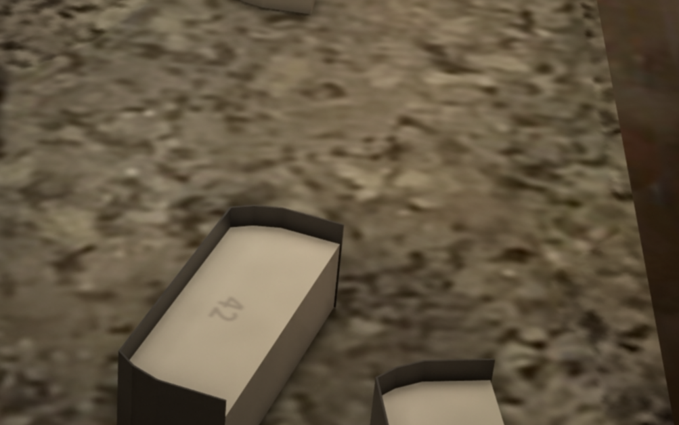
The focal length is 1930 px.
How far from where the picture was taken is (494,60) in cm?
54.8

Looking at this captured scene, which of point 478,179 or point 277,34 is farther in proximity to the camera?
point 277,34

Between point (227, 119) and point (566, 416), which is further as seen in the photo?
point (227, 119)

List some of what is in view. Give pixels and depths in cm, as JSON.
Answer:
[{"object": "off-white block", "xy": [257, 312], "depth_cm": 41.0}]

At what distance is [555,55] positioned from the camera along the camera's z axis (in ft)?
1.81

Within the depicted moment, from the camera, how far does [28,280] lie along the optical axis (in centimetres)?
44.4

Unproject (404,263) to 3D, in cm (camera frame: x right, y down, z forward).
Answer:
(1.6, 1.2, 46.2)

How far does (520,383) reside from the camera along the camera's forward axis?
1.401 feet

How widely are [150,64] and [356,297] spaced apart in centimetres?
11.6

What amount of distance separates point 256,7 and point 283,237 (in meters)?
0.14

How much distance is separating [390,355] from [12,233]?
3.82 inches

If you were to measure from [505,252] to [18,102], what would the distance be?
0.14 metres

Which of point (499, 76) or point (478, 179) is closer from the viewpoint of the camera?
point (478, 179)

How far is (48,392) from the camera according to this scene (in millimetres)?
411

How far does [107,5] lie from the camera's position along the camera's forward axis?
1.824ft

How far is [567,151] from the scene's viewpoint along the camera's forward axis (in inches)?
20.08

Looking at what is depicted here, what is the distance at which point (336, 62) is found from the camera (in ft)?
1.77

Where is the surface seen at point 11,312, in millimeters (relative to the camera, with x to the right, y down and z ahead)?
(-74, 22, 433)
